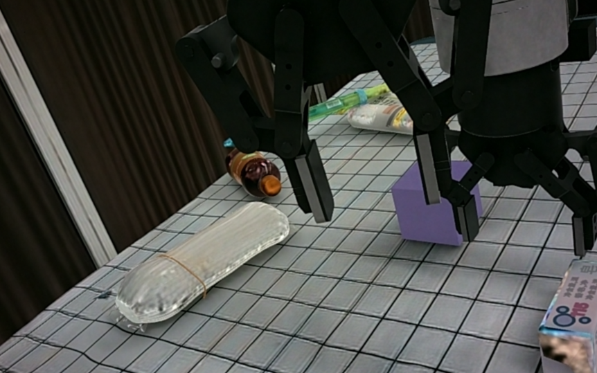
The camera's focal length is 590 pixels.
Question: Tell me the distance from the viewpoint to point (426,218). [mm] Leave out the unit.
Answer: 626

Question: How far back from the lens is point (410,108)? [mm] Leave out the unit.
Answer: 252

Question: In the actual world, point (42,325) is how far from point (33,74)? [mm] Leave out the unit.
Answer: 323

